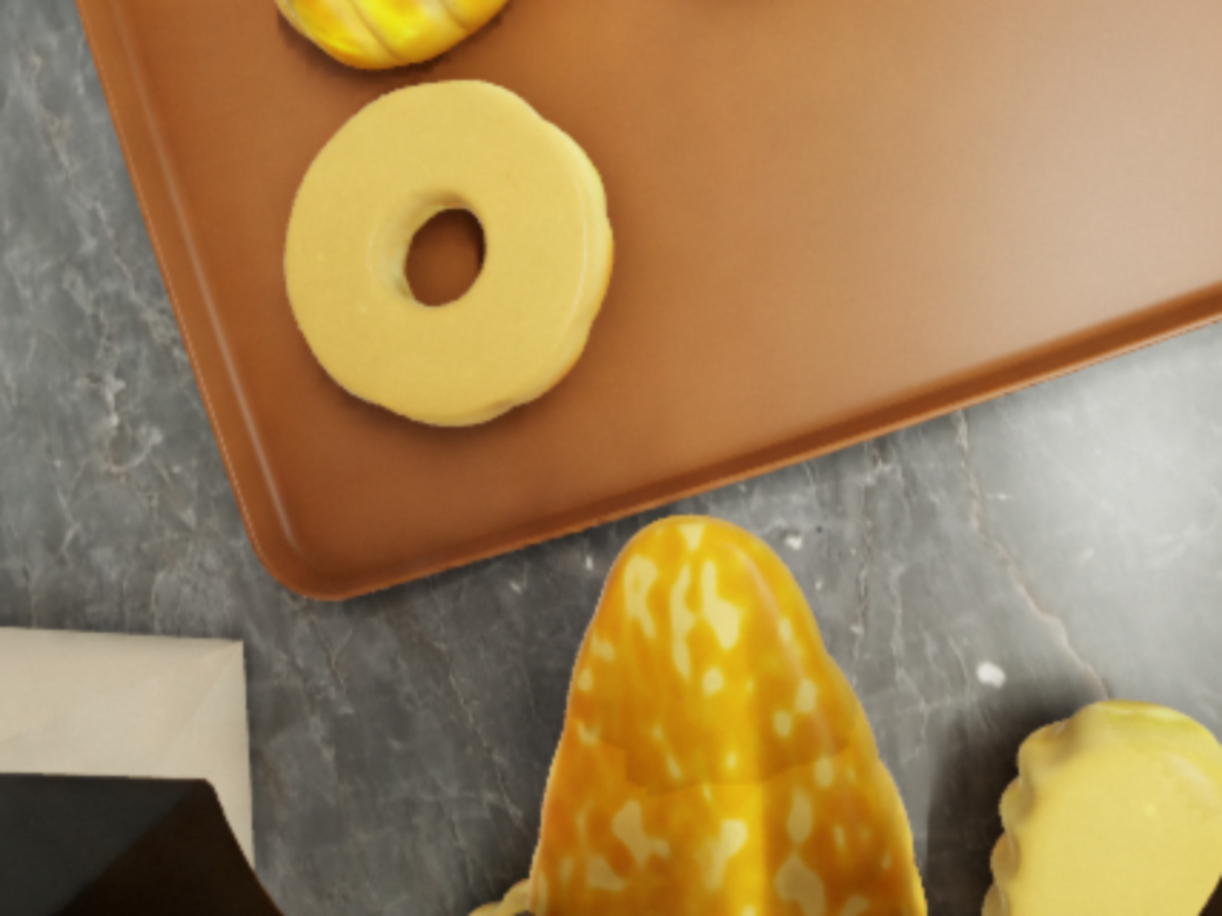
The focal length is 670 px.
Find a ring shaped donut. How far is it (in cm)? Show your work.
Location: (565, 224)
Edges: (386, 406), (512, 91)
Apparent size = √((512 - 386)² + (406 - 91)²) = 339 px
Physical size ≈ 10.0 cm
Depth = focal length × physical size / apparent size = 670 × 10.0 / 339 = 19.8 cm
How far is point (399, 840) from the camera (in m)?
0.240
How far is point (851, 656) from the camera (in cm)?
21.1
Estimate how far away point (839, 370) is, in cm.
20.5
